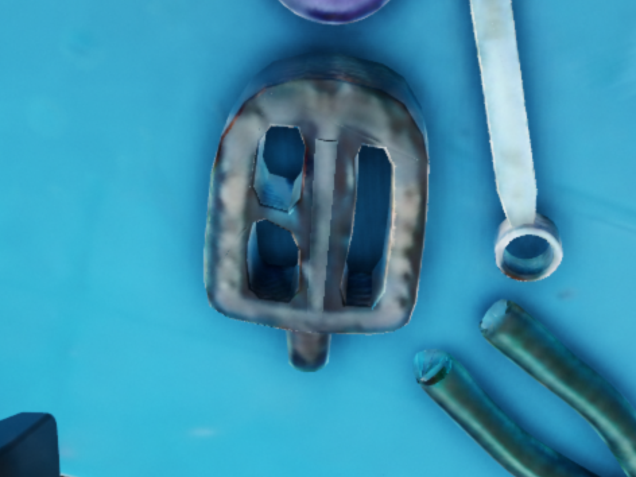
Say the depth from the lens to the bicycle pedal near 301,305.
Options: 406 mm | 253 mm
253 mm
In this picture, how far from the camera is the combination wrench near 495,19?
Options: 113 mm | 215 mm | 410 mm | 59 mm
215 mm
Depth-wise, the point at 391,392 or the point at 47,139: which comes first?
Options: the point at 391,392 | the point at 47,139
the point at 47,139
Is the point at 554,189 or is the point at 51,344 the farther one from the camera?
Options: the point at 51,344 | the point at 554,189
the point at 51,344
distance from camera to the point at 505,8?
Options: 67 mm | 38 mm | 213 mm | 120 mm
213 mm
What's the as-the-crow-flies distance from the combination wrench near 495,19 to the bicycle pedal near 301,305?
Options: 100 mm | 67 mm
100 mm
